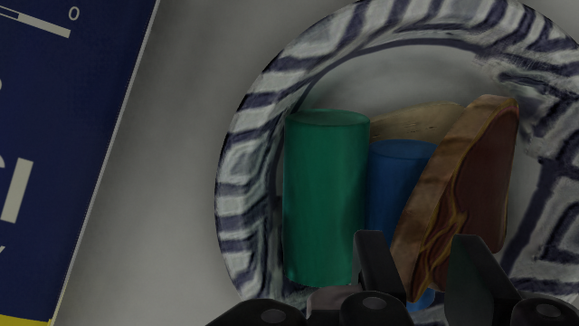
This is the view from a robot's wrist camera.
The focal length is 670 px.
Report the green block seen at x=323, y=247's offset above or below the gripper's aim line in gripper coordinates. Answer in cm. Down: 2.3 centimetres
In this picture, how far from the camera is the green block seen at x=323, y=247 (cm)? 23.8 centimetres
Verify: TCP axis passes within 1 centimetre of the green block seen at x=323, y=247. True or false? False
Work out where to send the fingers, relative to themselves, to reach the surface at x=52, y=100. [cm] Left: 10.3 centimetres, up: 3.3 centimetres and forward: 5.0 centimetres
